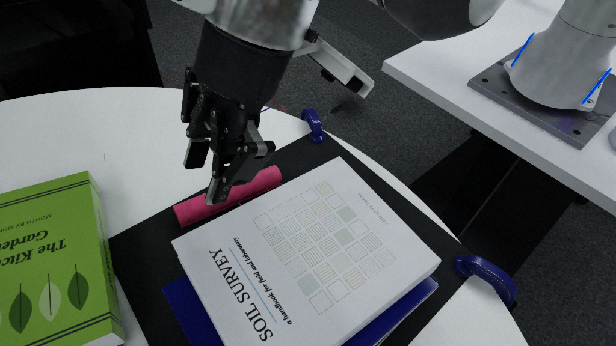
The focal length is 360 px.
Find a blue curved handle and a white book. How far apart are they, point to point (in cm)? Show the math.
Blue curved handle: at (505, 282), depth ~ 47.8 cm
White book: at (344, 250), depth ~ 39.4 cm
Gap across the image ~ 23.1 cm
Depth gap = 47.8 - 39.4 = 8.4 cm
Distance = sqrt(gap across the image**2 + depth gap**2) = sqrt(23.1**2 + 8.4**2) = 24.6 cm
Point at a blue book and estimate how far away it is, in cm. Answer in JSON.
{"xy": [190, 308], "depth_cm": 37.7}
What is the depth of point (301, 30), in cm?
27.2
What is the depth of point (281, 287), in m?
0.36
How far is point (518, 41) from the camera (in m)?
0.93
